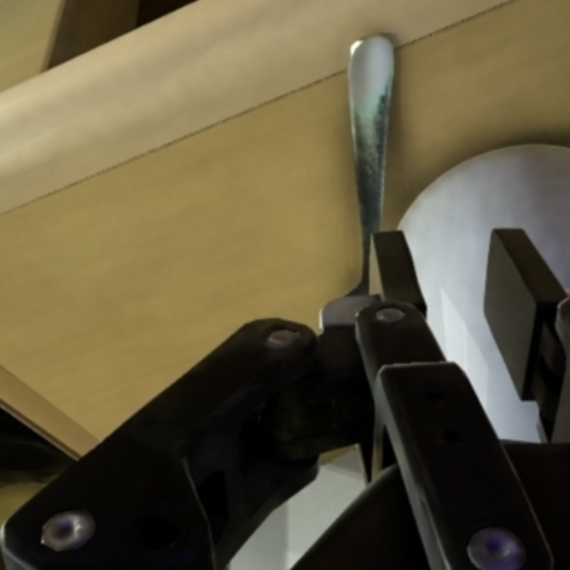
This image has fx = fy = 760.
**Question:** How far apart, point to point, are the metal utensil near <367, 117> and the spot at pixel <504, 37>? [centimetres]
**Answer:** 4.3 cm

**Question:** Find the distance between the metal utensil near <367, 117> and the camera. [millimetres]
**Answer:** 223 mm

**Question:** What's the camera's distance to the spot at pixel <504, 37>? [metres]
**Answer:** 0.211 m

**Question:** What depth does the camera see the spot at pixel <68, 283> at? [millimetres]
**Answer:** 274 mm

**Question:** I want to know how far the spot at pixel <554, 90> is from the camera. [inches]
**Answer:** 8.8 in

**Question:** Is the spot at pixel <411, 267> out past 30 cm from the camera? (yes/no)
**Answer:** No

